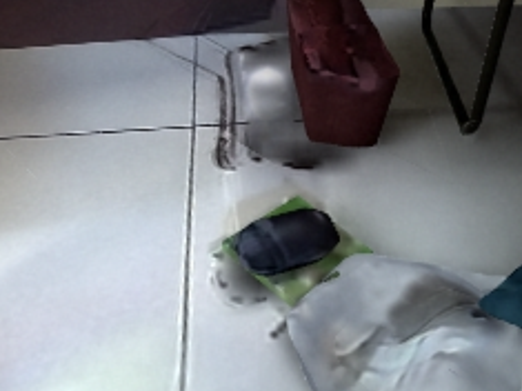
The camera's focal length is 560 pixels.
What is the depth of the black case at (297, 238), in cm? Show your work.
Physical size ≈ 9.7 cm
Edges: (235, 254), (337, 229)
Size in the image = √((337 − 235)² + (254 − 229)²) = 105 px
Distance = focal length × physical size / size in the image = 560 × 9.7 / 105 = 51.7 cm
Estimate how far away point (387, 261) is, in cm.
49.8
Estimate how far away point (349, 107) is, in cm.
59.9
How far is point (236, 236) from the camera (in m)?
0.519
